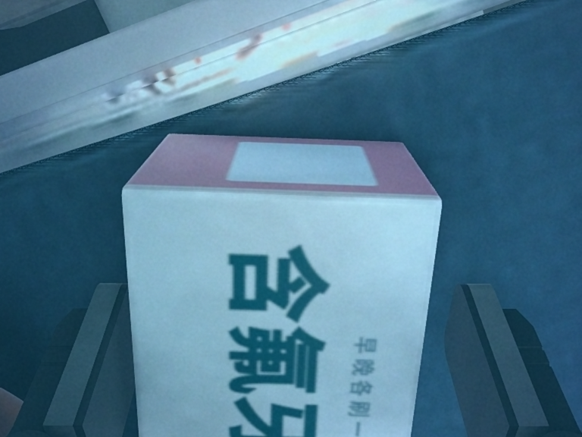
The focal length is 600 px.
Compared with the fingertips, the surface at (x=564, y=371) sits off to the side by 7.8 cm right.
In the gripper's forward direction, the gap from the tips to the surface at (x=389, y=124) measures 3.4 cm.
The distance separating the surface at (x=466, y=235) from the fingertips is 5.2 cm.
Aligning the TCP with the surface at (x=389, y=124) requires a shift to the right.
The depth at the surface at (x=564, y=371) is 17.1 cm.
